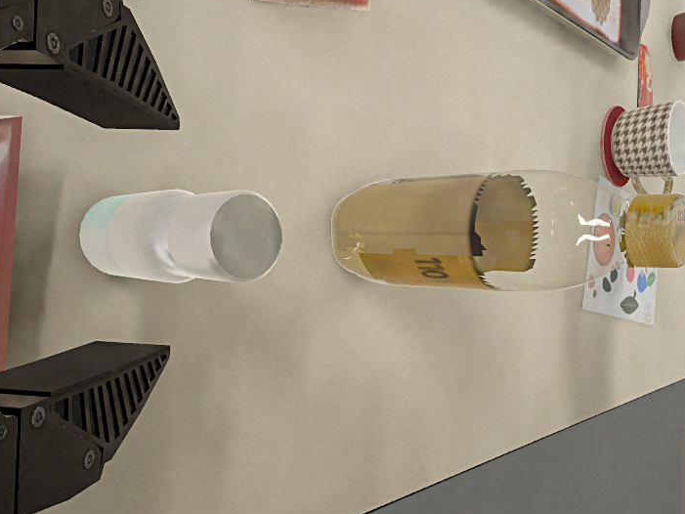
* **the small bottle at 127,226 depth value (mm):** 210
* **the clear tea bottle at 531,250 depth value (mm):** 247
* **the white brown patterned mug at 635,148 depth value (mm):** 592
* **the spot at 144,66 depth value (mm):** 170
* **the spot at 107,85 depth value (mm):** 149
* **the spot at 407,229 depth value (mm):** 293
